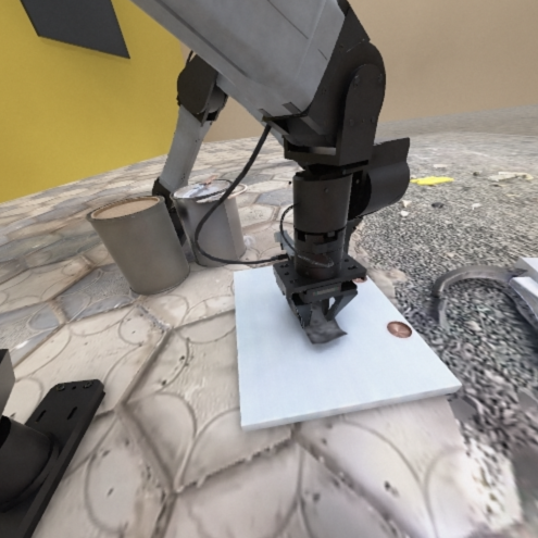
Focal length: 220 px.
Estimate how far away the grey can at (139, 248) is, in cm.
43.2
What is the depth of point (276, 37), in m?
0.123
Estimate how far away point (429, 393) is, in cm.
25.3
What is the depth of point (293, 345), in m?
0.314
